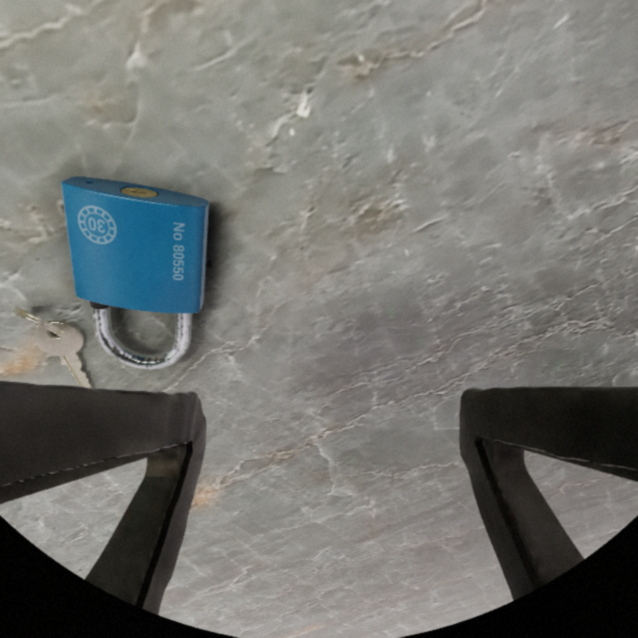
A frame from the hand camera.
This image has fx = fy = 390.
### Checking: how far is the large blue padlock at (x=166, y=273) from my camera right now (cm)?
11.4cm.

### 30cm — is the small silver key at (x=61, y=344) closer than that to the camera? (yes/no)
Yes.

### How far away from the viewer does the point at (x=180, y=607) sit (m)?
0.244m.

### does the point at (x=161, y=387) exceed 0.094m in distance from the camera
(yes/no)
Yes.

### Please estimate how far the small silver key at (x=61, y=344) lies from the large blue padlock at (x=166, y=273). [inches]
2.2in.

